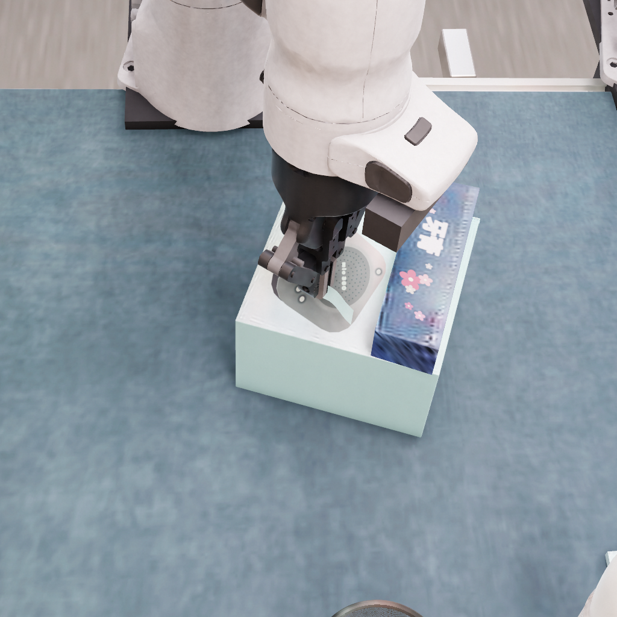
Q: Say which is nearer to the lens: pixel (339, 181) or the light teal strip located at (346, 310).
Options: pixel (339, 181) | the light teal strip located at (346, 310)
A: pixel (339, 181)
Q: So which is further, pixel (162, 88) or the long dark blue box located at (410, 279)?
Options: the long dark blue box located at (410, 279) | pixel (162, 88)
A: pixel (162, 88)
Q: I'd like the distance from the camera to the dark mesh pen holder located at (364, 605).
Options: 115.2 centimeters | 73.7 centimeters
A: 73.7 centimeters
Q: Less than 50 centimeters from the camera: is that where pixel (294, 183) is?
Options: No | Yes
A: No
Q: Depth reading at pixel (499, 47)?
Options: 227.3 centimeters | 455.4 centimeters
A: 227.3 centimeters
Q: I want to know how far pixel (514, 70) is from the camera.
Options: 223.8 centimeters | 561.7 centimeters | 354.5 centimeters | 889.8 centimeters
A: 223.8 centimeters
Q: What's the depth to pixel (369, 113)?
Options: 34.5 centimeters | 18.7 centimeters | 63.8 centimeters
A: 63.8 centimeters
